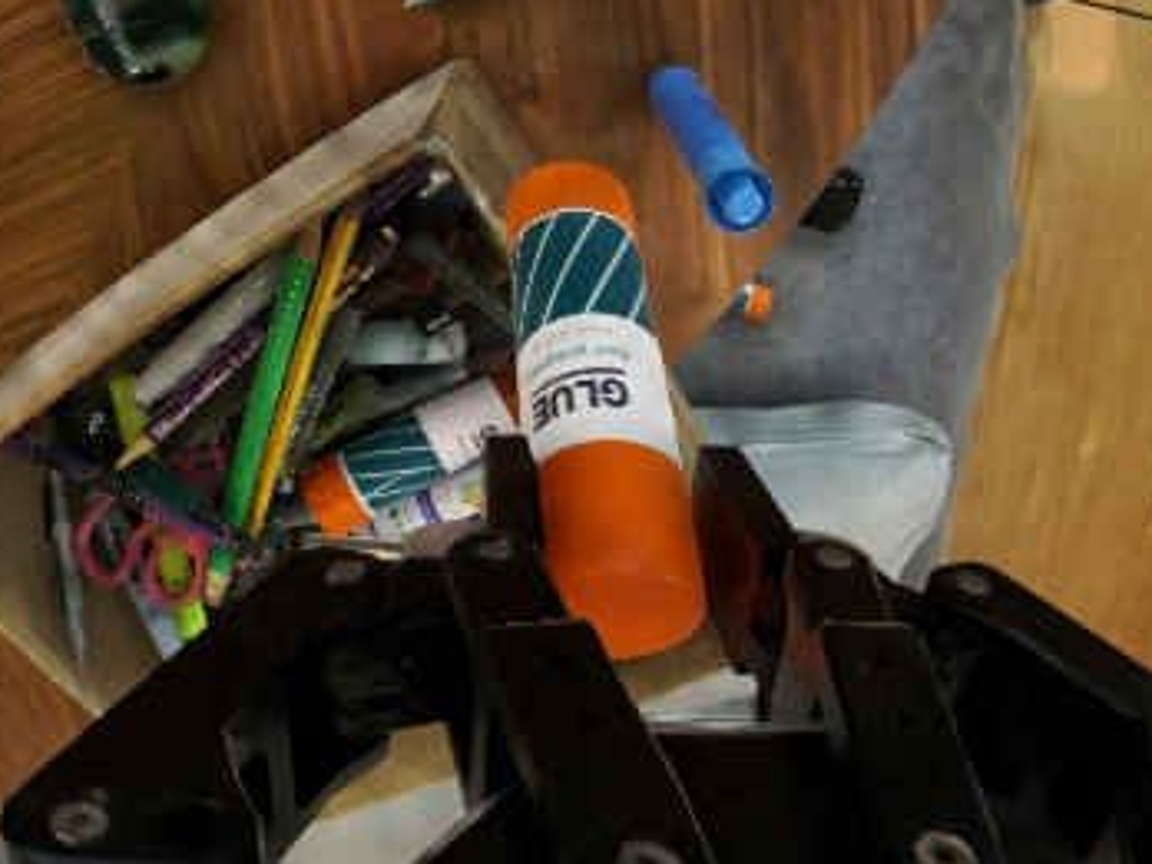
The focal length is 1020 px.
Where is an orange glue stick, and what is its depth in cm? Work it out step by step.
Location: (564, 326)
Endpoints: (516, 332), (651, 307)
Apparent size = √((651 - 516)² + (332 - 307)²) = 137 px
Physical size ≈ 2.6 cm
Distance from the camera = focal length · physical size / apparent size = 1020 · 2.6 / 137 = 19.4 cm
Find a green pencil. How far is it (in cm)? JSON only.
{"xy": [292, 276], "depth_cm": 29.8}
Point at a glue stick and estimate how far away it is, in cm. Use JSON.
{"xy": [422, 448], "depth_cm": 35.4}
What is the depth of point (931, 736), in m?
0.087
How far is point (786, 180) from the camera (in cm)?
33.5
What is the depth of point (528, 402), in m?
0.175
